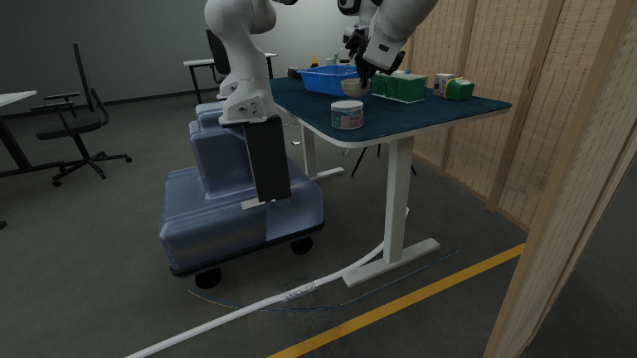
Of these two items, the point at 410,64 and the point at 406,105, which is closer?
the point at 406,105

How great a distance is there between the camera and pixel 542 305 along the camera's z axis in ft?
2.821

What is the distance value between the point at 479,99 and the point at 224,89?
1164 mm

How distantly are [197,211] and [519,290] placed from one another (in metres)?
1.079

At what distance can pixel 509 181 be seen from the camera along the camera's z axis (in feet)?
5.097

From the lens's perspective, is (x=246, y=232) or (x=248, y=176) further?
(x=248, y=176)

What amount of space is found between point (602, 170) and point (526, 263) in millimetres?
338

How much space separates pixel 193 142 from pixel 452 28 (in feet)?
5.681

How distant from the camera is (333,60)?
187.2 cm

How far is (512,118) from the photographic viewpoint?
1.485 meters

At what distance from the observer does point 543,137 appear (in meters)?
1.328

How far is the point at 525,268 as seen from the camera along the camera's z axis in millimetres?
466

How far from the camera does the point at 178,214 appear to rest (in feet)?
3.845

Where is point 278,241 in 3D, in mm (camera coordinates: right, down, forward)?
(-189, 295, 1296)

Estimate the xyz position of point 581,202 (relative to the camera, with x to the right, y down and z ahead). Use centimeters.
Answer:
(56.4, 5.1, 59.0)

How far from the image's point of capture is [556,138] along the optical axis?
126.6 cm

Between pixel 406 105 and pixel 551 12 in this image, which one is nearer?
pixel 406 105
